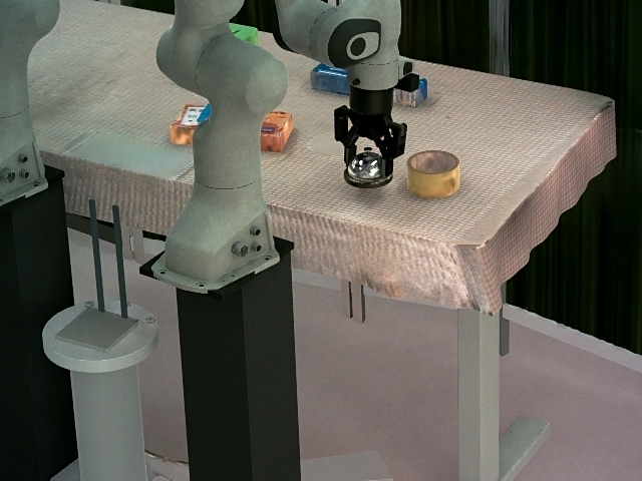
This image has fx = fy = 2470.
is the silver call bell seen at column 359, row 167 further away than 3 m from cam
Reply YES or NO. YES
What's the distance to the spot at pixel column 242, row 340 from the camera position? The depth is 4.1 m.
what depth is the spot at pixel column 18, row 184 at I'd estimate 4.3 m.
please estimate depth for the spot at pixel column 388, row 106 4.2 m from the camera.
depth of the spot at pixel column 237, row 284 Roughly 4.0 m.
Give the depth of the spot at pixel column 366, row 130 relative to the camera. Around 4.2 m.
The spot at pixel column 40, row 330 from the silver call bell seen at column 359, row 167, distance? That's roughly 0.7 m.
